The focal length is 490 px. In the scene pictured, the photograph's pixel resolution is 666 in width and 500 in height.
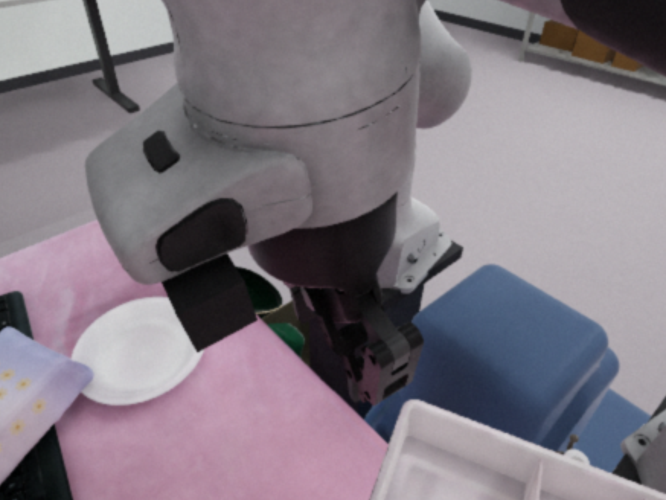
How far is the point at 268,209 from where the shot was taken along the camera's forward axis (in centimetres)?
16.4

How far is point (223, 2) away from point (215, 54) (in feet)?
0.061

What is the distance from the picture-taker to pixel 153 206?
0.508ft

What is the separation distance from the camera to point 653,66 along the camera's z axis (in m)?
0.126

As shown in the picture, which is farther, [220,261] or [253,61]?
[220,261]

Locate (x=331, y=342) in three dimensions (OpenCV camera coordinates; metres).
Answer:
(-0.002, 0.048, 0.259)

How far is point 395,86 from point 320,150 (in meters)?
0.031

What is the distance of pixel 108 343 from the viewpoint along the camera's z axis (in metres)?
0.682

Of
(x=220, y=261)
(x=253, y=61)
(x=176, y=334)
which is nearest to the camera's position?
(x=253, y=61)

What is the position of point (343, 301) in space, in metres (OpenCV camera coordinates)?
(0.004, 0.023, 0.229)

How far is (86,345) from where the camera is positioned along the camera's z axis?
0.659m

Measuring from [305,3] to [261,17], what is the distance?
0.012m

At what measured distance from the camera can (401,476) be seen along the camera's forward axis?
347 millimetres

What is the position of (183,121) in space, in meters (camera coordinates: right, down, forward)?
(-0.055, -0.047, 0.172)

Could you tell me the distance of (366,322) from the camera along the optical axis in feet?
0.760

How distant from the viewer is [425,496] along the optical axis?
0.338 m

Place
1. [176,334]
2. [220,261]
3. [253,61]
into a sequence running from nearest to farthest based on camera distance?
[253,61], [220,261], [176,334]

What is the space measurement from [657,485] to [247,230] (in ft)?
1.820

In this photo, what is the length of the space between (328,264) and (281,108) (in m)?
0.082

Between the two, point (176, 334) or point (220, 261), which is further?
point (176, 334)

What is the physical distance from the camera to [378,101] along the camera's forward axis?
149 mm

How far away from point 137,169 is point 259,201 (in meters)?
0.046
